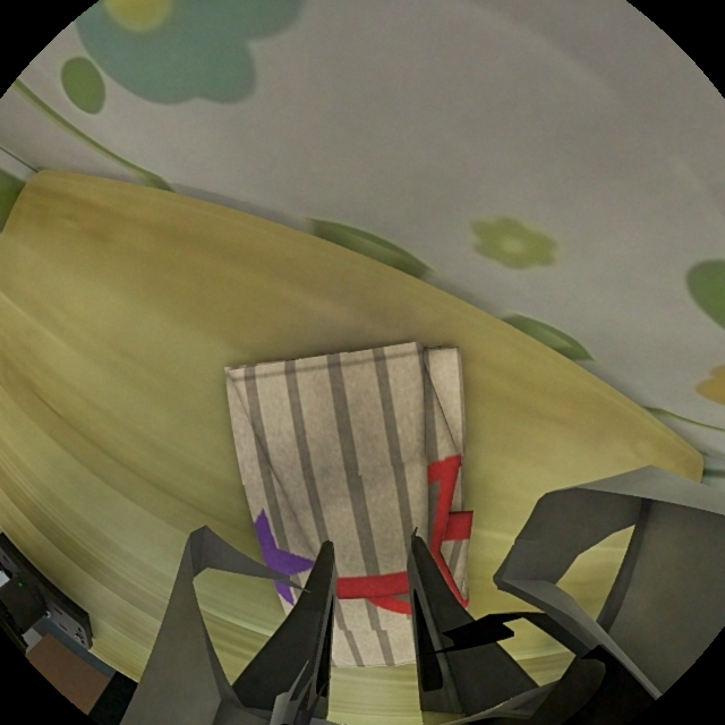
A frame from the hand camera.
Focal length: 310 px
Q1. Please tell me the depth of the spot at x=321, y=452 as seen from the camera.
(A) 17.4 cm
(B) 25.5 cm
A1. A

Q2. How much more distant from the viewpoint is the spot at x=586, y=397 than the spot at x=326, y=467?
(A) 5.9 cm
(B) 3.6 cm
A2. B

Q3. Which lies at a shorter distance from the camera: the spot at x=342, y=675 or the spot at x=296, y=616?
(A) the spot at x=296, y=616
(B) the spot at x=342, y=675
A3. A

